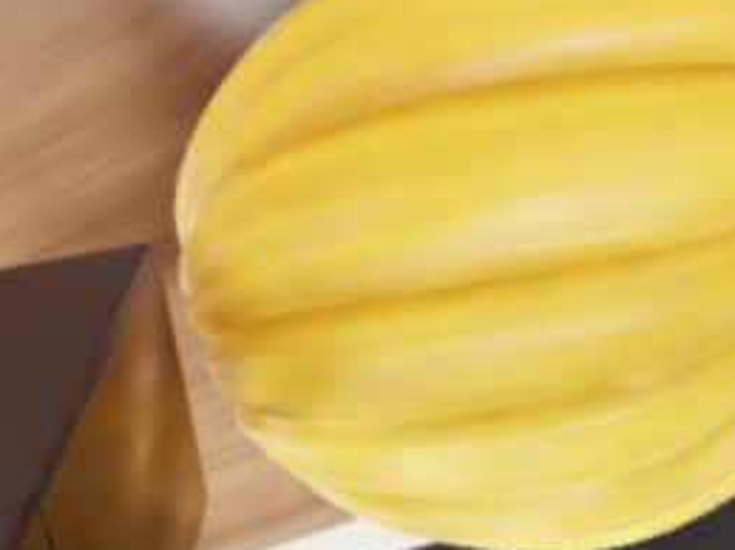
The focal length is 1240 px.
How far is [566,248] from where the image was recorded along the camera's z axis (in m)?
0.07

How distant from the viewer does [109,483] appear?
0.07m

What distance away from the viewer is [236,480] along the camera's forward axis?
0.14m

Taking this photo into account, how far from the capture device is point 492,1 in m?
0.07

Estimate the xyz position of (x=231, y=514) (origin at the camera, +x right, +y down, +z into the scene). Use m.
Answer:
(-0.016, 0.029, 0.153)

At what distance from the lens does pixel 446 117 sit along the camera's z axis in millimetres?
72

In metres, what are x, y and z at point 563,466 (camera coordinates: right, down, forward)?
(0.013, 0.012, 0.079)

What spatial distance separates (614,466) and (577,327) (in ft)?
0.04

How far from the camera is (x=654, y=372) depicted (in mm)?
75

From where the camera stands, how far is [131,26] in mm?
85

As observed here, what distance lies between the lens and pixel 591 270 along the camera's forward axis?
0.237 ft

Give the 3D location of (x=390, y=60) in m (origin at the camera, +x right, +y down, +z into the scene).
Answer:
(0.001, -0.013, 0.073)

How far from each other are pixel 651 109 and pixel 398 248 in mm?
17

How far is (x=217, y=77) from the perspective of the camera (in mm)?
88
